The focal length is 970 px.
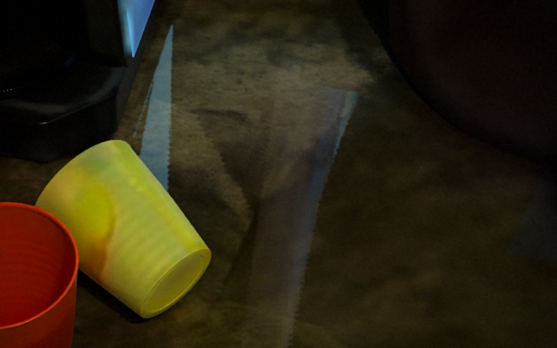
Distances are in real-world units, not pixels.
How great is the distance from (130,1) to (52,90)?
7.9 centimetres

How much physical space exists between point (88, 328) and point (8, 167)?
138 millimetres

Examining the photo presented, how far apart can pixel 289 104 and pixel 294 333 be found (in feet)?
0.643

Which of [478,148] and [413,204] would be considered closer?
[413,204]

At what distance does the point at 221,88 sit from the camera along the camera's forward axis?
0.705m

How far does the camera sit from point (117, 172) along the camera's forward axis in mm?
546

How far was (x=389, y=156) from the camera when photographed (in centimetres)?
67.6

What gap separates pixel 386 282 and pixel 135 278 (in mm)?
163

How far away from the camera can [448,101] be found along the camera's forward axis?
2.322 ft

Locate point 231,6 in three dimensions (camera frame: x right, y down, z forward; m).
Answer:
(-0.037, -0.134, 0.771)

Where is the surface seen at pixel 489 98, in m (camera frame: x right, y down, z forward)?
(0.154, -0.055, 0.703)

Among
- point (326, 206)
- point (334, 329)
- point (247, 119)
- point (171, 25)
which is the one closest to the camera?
point (334, 329)

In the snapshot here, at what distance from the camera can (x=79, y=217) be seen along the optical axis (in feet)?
1.760

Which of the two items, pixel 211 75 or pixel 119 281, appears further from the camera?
pixel 211 75

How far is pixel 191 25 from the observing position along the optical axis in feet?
2.460

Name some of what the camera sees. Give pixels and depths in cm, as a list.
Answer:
- yellow green cup [122, 232]: 53.1 cm

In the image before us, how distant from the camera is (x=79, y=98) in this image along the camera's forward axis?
0.628 meters

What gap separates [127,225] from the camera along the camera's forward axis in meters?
0.532
